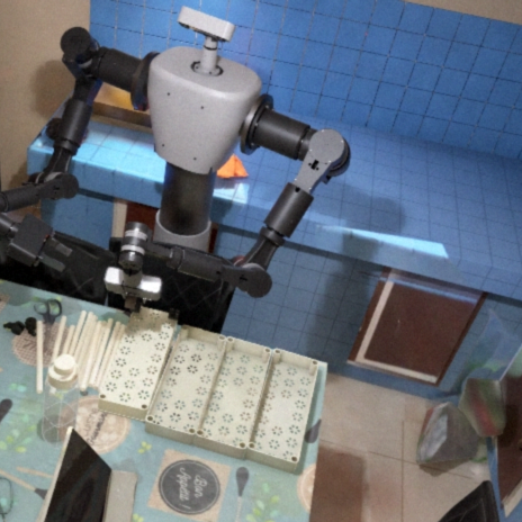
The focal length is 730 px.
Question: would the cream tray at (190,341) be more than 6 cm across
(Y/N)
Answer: Y

